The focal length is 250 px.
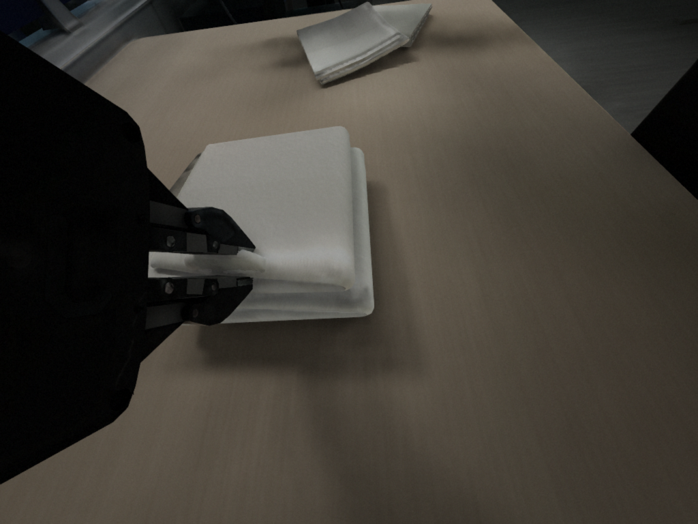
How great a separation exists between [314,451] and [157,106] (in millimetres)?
578

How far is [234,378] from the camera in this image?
193 mm

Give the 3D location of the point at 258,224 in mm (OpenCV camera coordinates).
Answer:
(-62, -26, 174)

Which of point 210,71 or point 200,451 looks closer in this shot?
point 200,451

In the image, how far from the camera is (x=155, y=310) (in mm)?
96

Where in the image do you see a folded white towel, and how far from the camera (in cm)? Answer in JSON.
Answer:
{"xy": [332, 44], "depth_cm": 44.9}

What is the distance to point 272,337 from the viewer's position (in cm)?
20.7

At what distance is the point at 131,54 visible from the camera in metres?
0.595

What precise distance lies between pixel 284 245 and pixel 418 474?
163mm

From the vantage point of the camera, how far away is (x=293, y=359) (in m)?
0.196

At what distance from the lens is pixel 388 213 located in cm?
26.4

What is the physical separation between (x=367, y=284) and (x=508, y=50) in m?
0.508

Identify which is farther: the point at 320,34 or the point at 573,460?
the point at 320,34

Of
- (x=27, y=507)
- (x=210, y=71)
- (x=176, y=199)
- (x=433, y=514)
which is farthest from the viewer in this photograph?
(x=210, y=71)

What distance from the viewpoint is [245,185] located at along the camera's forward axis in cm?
20.2

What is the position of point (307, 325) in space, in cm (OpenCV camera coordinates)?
(-3.4, 5.2, 21.0)

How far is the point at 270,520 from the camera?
15.0 centimetres

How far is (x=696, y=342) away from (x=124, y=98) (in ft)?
2.660
